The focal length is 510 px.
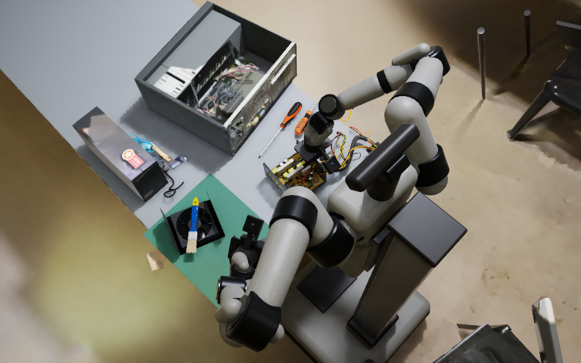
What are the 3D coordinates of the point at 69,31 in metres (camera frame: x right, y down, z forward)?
(-0.867, -0.589, 1.985)

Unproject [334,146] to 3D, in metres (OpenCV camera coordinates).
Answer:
(0.148, -0.117, 1.691)

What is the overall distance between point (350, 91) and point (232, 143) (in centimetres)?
52.7

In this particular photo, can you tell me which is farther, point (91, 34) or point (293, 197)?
point (91, 34)

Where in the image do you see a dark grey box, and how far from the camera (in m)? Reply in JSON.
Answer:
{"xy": [97, 126], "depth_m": 1.604}

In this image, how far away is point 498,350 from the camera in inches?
67.58

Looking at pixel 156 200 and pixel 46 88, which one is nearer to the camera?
pixel 156 200

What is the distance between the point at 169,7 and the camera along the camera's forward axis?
2.029 meters

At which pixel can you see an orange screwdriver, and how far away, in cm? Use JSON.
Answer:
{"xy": [301, 125], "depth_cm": 173.7}

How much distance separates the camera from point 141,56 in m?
1.924

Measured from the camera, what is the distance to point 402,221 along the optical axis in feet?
3.398

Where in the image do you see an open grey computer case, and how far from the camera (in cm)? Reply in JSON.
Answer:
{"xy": [213, 76], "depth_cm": 179.7}

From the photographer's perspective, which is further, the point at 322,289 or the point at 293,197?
the point at 322,289

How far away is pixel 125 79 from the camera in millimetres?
1878

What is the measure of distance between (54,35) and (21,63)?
171mm

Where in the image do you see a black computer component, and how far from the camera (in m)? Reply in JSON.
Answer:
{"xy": [210, 231], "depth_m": 1.578}

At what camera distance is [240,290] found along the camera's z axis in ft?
3.495

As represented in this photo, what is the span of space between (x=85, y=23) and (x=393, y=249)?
61.87 inches

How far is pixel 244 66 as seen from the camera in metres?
1.793

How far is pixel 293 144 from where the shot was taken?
174.1cm

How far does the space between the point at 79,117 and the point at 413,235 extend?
4.322 feet
